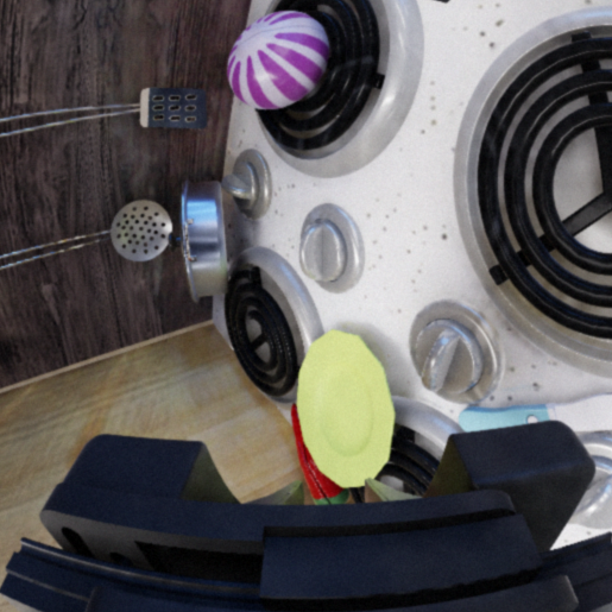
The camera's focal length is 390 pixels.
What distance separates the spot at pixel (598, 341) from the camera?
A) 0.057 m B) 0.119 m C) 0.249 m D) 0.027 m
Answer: B
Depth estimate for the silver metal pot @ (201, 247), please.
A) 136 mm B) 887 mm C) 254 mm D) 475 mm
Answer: C
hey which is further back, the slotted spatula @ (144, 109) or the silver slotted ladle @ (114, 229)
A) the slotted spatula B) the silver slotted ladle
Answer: B
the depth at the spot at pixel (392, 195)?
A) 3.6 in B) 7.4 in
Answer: B
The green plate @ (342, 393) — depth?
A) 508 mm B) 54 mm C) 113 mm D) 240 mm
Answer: D
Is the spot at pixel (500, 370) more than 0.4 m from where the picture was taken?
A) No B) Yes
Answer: A
